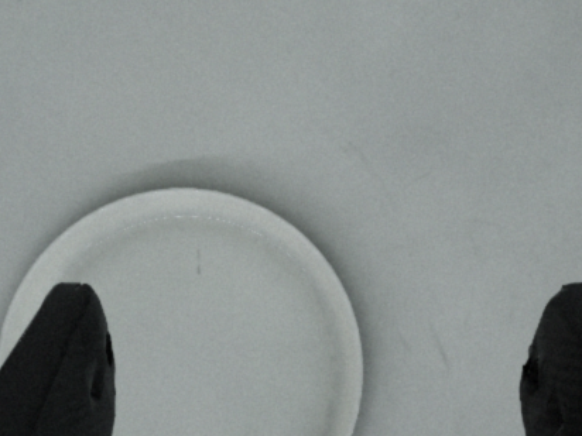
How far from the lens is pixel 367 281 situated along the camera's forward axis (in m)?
0.382

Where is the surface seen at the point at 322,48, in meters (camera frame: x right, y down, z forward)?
(0.018, -0.097, 0.409)

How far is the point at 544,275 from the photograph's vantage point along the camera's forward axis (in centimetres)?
38.5

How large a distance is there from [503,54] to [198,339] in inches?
9.29

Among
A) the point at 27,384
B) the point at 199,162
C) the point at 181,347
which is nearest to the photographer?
the point at 27,384

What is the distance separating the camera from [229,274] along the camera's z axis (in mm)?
377

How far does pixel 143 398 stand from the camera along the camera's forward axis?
0.362 meters

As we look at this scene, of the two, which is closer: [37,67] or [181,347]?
[181,347]

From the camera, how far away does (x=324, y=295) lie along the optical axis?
373mm

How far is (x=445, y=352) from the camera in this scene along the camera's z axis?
1.231 feet

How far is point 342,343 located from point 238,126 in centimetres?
13.4

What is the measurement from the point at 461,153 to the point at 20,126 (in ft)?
0.815

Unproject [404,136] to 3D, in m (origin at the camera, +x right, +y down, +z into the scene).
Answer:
(0.064, -0.046, 0.400)

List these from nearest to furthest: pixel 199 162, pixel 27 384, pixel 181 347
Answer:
1. pixel 27 384
2. pixel 181 347
3. pixel 199 162

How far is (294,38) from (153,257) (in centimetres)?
14.9

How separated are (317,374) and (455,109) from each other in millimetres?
168

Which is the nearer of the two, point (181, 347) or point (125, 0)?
point (181, 347)

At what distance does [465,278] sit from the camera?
384 mm

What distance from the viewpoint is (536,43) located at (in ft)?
1.354

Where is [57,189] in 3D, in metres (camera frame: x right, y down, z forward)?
(-0.130, -0.016, 0.389)

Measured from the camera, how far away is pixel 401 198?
1.287 ft

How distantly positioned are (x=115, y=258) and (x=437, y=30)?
8.82 inches
